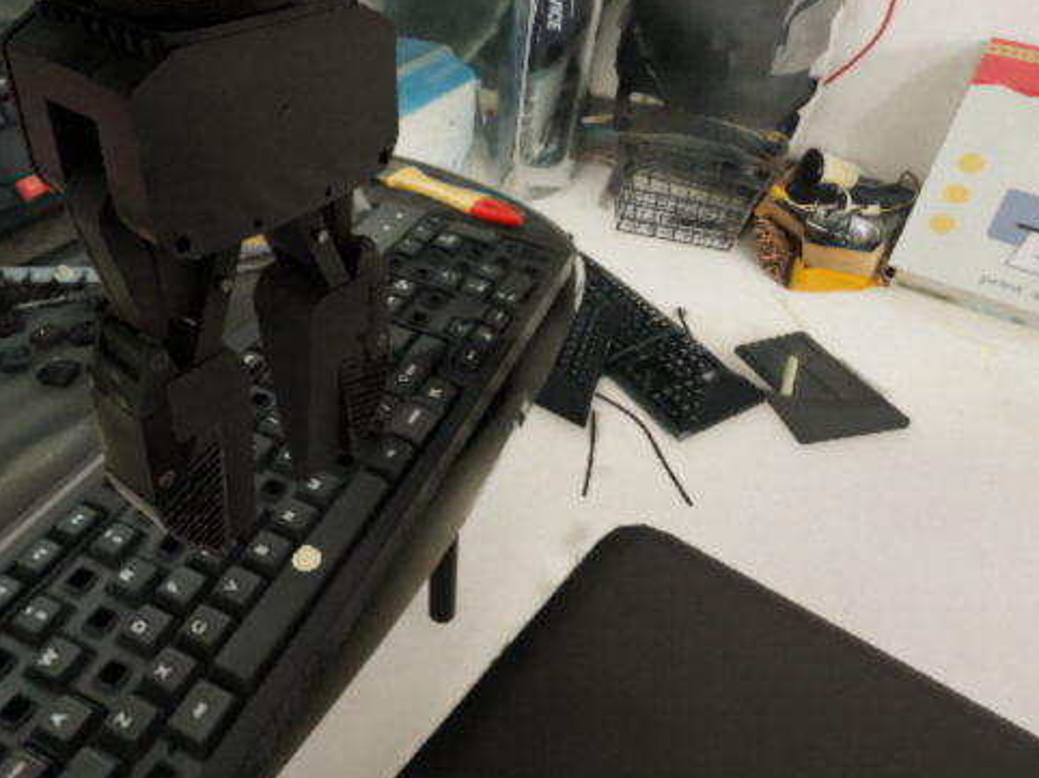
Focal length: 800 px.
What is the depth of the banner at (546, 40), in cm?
124.3
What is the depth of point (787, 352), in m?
1.16
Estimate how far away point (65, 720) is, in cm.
25.5
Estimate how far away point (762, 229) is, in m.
1.39
